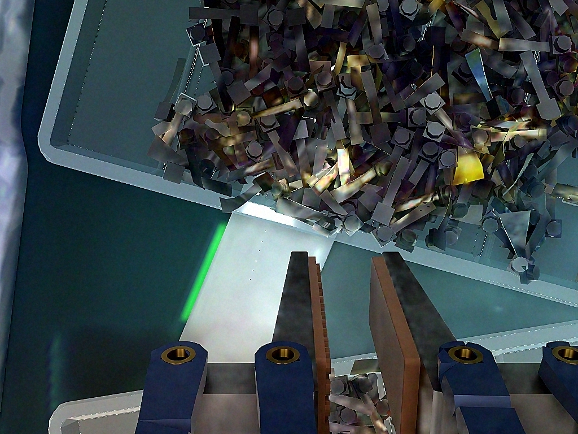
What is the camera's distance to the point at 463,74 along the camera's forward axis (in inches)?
10.32

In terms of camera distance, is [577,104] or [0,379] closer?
[577,104]

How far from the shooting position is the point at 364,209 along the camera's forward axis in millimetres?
273

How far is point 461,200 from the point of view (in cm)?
26.3

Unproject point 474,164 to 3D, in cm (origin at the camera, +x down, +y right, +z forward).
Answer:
(-2.1, 7.3, 25.8)

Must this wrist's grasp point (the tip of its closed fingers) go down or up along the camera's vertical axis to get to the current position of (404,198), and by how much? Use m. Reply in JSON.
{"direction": "up", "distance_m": 0.028}

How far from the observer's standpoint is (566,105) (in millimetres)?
265

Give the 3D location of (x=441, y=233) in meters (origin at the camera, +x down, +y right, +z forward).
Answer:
(0.006, 0.061, 0.262)

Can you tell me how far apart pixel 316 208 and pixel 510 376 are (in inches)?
6.43

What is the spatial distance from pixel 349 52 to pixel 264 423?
20.0 centimetres

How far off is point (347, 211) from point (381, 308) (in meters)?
0.114

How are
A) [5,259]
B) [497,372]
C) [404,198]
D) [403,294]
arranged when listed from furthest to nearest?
1. [5,259]
2. [404,198]
3. [403,294]
4. [497,372]

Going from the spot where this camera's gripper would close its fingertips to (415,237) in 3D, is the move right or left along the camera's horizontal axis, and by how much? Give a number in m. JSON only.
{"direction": "right", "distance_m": 0.035}

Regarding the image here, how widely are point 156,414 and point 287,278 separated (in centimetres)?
6.4

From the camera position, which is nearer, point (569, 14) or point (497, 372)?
point (497, 372)

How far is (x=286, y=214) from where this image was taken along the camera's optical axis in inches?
10.40

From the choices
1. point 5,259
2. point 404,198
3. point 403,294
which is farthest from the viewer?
point 5,259

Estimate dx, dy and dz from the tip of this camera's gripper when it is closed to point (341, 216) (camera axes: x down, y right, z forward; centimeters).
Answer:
(-2.1, 0.6, 8.7)

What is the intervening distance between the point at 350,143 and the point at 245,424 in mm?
171

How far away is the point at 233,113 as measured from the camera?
0.898 ft

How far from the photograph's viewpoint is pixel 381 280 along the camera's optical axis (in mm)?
159

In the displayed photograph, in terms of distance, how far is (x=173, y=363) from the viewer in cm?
11.3

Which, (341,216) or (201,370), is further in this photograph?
(341,216)

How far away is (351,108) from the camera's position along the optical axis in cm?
26.1

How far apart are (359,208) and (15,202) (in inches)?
6.11

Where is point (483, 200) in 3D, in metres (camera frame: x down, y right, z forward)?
(-0.007, 0.080, 0.270)

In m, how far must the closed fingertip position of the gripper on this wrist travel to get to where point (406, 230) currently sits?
0.092
